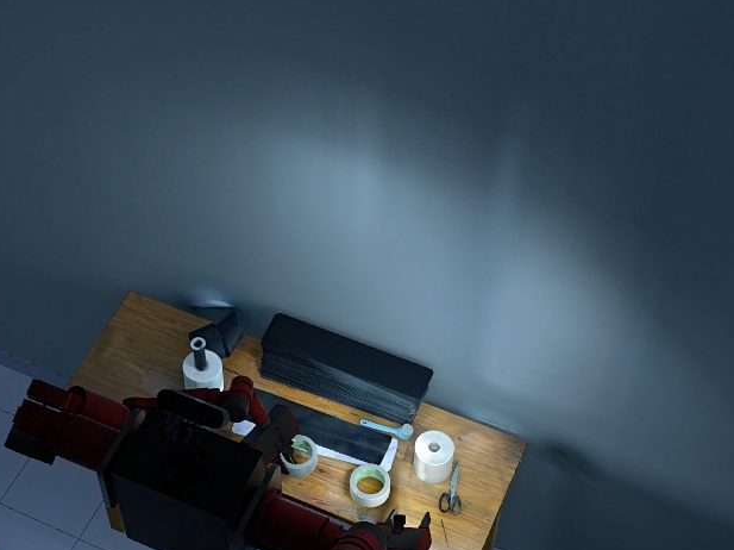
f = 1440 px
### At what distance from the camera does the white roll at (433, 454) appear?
3.74 metres.

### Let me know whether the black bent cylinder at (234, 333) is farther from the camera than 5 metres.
Nope.

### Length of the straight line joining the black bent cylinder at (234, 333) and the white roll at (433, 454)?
0.67 metres.

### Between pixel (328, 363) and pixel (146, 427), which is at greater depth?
Pixel (328, 363).

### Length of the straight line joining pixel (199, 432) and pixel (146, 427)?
0.21 metres.

